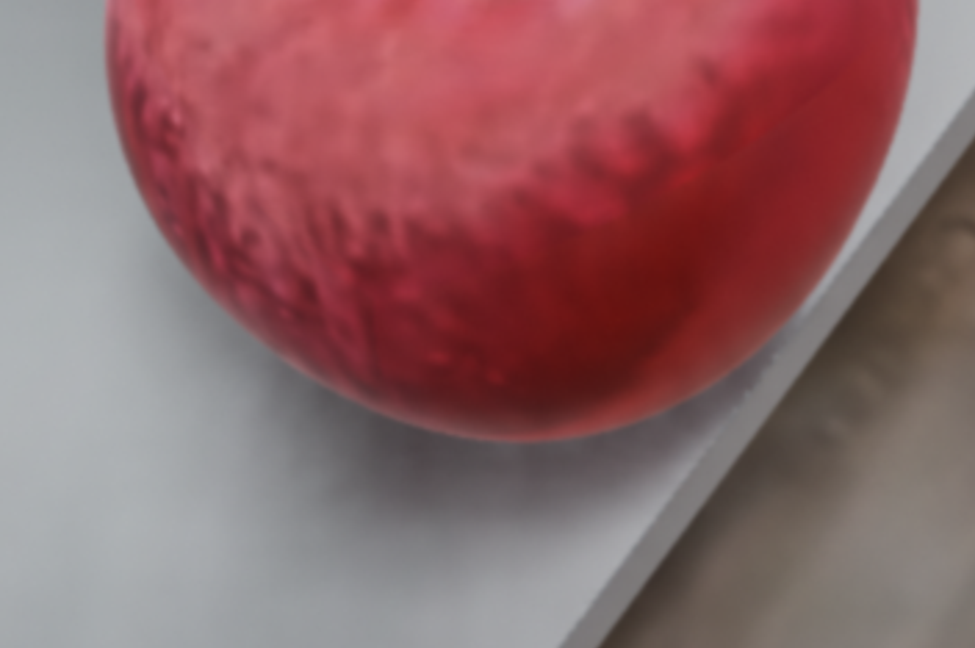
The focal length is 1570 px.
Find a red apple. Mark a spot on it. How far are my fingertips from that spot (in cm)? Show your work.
Where the fingertips would meet: pixel (348, 486), depth ≈ 7.9 cm
Red apple: pixel (333, 101), depth ≈ 11.9 cm
Forward = object depth - fingertip depth = 11.9 - 7.9 = 4.0 cm
Right of the fingertips ≈ -1.0 cm
Down from the fingertips ≈ -2.6 cm
Total distance = sqrt(forward^2 + right^2 + down^2) = sqrt(4.0^2 + (-1.0)^2 + (-2.6)^2) = 4.9 cm
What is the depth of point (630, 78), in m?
0.120
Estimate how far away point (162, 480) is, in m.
0.171
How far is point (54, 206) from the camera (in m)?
0.181
